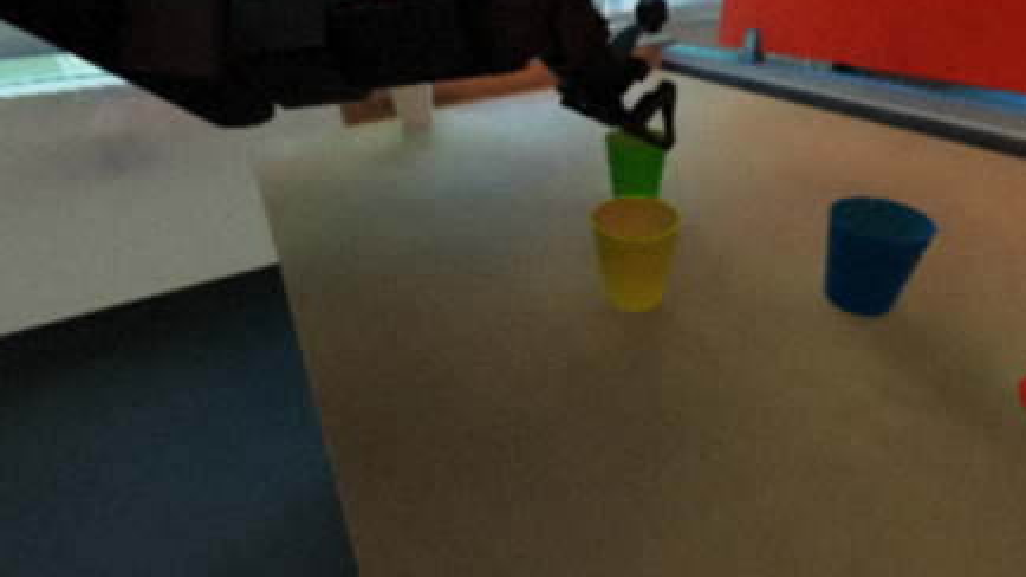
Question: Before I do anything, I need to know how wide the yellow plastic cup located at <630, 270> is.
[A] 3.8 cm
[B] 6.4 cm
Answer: [B]

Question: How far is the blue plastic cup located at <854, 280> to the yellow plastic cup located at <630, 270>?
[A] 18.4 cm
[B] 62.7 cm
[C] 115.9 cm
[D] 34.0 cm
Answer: [A]

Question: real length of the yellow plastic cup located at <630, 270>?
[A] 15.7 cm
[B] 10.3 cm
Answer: [B]

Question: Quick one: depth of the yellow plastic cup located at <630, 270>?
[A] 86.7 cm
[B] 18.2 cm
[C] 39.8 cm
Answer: [C]

